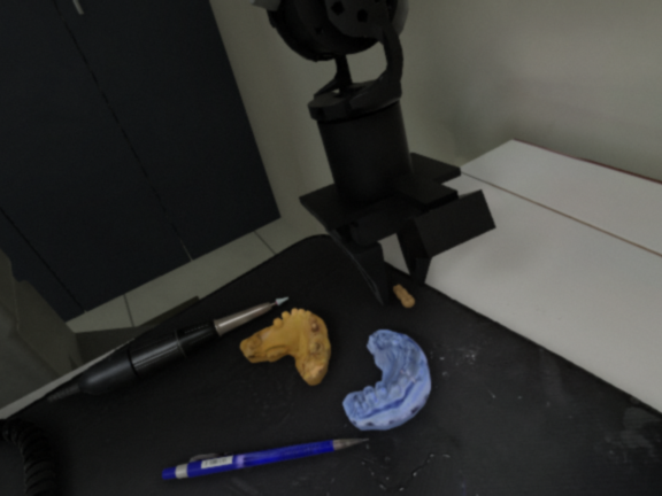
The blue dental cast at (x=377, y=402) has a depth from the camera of 256 mm.
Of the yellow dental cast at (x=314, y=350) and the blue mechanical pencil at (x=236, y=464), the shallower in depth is the blue mechanical pencil.
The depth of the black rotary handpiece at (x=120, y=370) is 321 mm.
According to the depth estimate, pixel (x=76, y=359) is 741 mm from the camera.
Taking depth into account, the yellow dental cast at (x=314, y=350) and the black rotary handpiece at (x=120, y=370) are 151 mm apart.
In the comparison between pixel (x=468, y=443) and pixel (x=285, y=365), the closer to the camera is pixel (x=468, y=443).
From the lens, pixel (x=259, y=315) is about 358 mm away.
